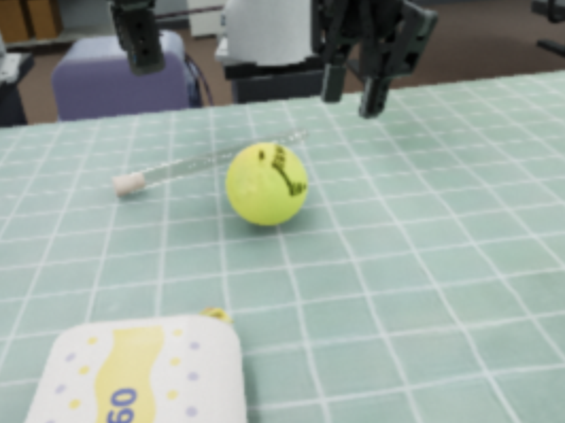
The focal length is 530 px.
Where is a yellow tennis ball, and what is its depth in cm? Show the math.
Position in the image: (255, 179)
Edges: (225, 183), (307, 183)
Size in pixels = 307 - 225 = 82 px
Real size ≈ 6.5 cm
Depth = focal length * real size / size in pixels = 530 * 6.5 / 82 = 42.0 cm
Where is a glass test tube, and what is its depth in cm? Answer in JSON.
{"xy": [141, 181], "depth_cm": 49.4}
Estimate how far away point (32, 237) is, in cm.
44.8
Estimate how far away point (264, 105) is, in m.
0.684
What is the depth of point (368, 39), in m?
0.464
